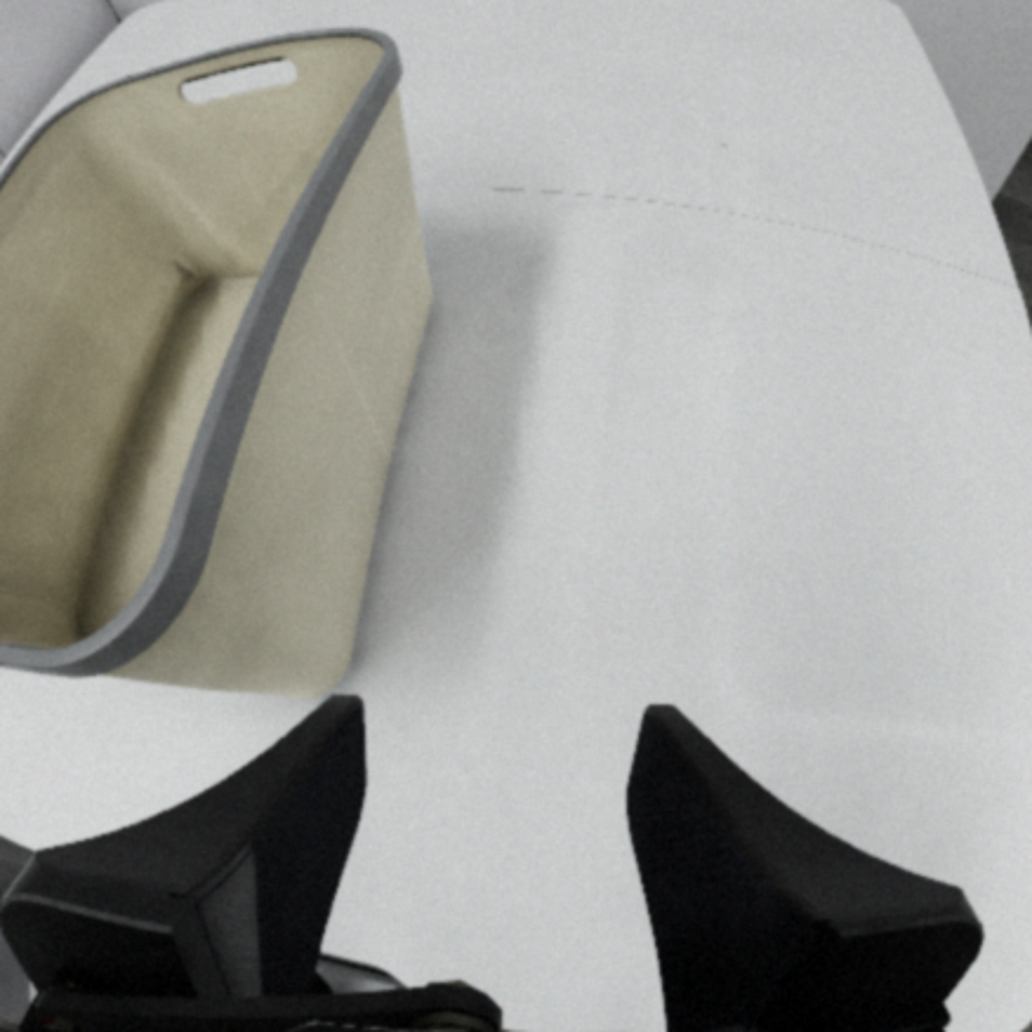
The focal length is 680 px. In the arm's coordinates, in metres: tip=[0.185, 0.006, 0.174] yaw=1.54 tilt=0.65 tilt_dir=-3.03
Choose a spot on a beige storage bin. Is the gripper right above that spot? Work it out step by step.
Beige storage bin: at (31, 458)
Spot straight below the gripper: (543, 763)
Error right in the picture ~ -0.331 m
Error up in the picture ~ 0.157 m
Picture right, in the arm's axes = (cos(yaw), sin(yaw)) = (cos(1.54), sin(1.54)) = (0.031, 1.000)
Picture up, in the arm's axes = (-sin(yaw), cos(yaw)) = (-1.000, 0.031)
Move = error right * picture right + error up * picture up = -0.331 * (0.031, 1.000) + 0.157 * (-1.000, 0.031) = (-0.167, -0.326) m
Goal = tip + move = (0.185, 0.006) + (-0.167, -0.326) = (0.018, -0.320) m
Distance to move = sqrt((-0.167)**2 + (-0.326)**2) = 0.366 m
Lined up (within 0.02 m)? 0.366 >= 0.02, so no
